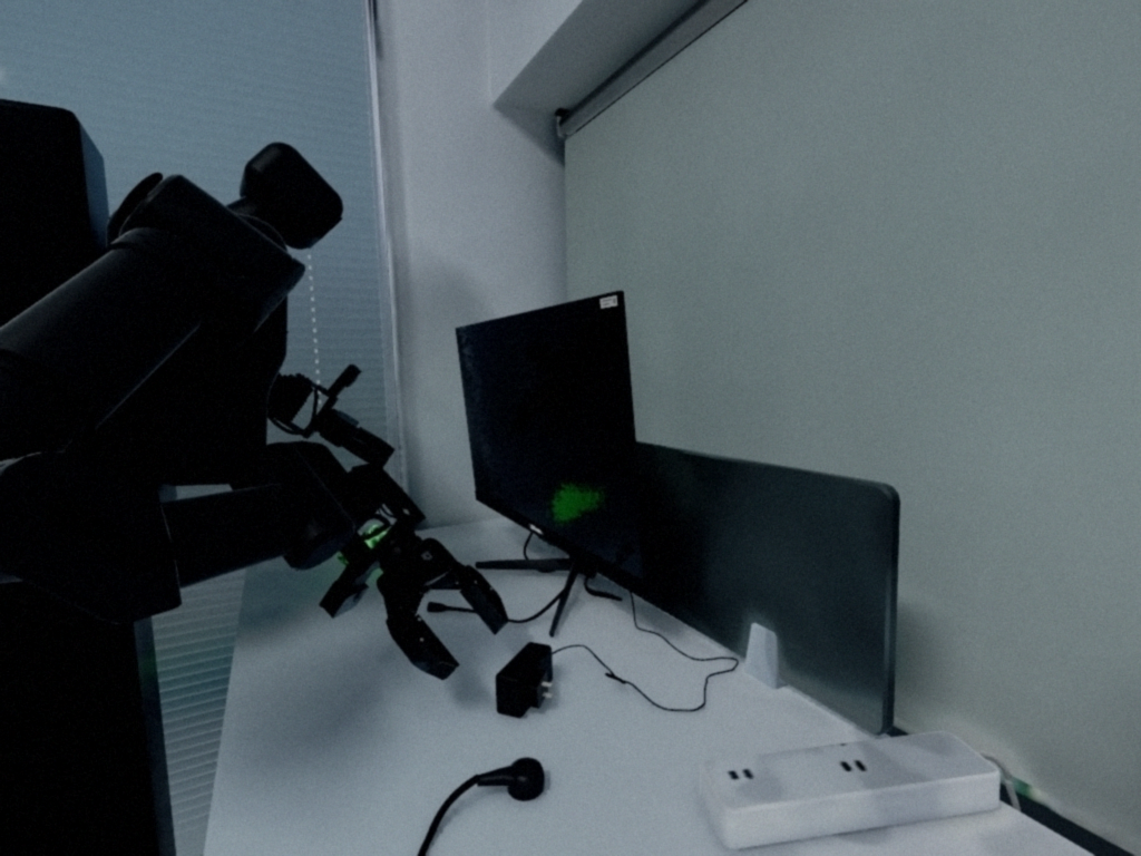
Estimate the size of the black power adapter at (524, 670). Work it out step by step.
True span ≈ 7.9 cm
Opposite edges: (524, 646), (524, 714)
Span in the image = 714 − 646 = 68 px
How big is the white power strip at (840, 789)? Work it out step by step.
True span ≈ 25.1 cm
Opposite edges: (704, 806), (998, 770)
Span in the image = √((998 − 704)² + (806 − 770)²) = 296 px
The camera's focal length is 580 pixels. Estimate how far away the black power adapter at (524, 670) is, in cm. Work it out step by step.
Distance from the camera = focal length × true span / span in the image = 580 × 7.9 / 68 = 67.4 cm
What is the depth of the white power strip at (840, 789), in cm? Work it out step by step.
Distance from the camera = focal length × true span / span in the image = 580 × 25.1 / 296 = 49.2 cm
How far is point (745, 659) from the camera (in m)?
0.718
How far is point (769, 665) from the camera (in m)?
0.684
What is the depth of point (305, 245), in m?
0.809
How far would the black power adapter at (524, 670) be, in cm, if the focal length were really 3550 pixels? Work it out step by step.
Distance from the camera = focal length × true span / span in the image = 3550 × 7.9 / 68 = 412.4 cm
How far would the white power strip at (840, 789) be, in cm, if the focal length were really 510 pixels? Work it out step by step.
Distance from the camera = focal length × true span / span in the image = 510 × 25.1 / 296 = 43.2 cm
